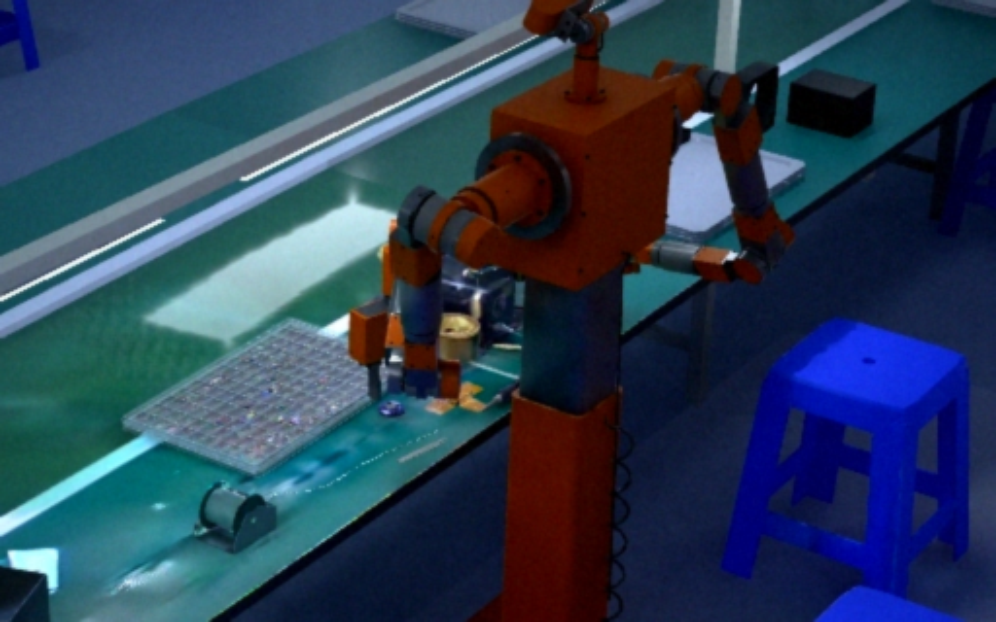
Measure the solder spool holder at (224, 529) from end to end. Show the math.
Physical size ≈ 11.5 cm
Edges: (200, 507), (268, 533)
Size in pixels = √((268 − 200)² + (533 − 507)²) = 73 px
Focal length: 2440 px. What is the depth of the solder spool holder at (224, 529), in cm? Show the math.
Distance = focal length × physical size / size in pixels = 2440 × 11.5 / 73 = 384.4 cm
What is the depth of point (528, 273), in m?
3.785
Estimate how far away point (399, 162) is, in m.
5.269
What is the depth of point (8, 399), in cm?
424.4
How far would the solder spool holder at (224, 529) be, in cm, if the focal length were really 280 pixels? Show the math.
Distance = focal length × physical size / size in pixels = 280 × 11.5 / 73 = 44.1 cm
